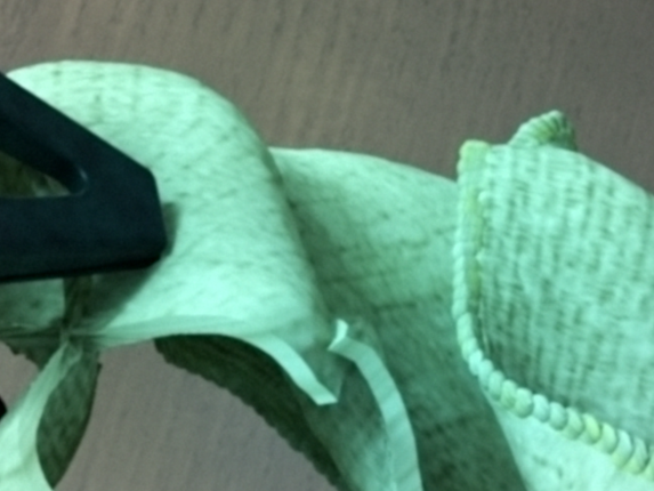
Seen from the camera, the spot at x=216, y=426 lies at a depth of 79 cm.
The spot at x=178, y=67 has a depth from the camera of 85 cm.
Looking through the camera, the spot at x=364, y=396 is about 58 cm away.
